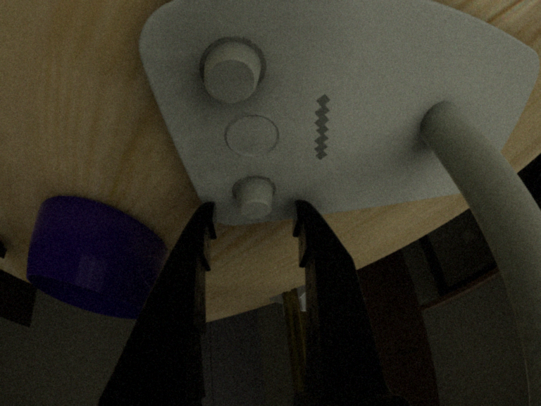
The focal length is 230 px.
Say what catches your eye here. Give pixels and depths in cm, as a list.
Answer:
- purple bowl (123, 250): 9.3 cm

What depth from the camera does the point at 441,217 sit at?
0.14 metres

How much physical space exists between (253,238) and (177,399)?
101mm

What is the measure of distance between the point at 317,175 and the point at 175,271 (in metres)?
0.05

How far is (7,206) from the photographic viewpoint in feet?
0.27

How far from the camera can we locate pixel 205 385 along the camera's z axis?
1.21 metres

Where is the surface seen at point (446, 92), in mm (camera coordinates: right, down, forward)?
(52, -33, 50)

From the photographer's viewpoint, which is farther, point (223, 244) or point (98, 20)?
point (223, 244)

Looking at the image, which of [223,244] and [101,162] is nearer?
[101,162]

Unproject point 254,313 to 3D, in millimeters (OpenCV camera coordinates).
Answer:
(-134, 931, 1816)

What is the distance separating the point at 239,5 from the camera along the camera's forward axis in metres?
0.03

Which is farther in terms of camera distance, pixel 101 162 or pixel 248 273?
pixel 248 273

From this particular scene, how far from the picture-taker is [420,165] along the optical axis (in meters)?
0.07

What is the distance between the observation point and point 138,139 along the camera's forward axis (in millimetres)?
71

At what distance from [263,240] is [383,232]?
82 millimetres

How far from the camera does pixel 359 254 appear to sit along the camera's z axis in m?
0.17

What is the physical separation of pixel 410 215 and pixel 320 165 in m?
0.10

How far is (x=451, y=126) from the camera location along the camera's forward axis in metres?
0.05
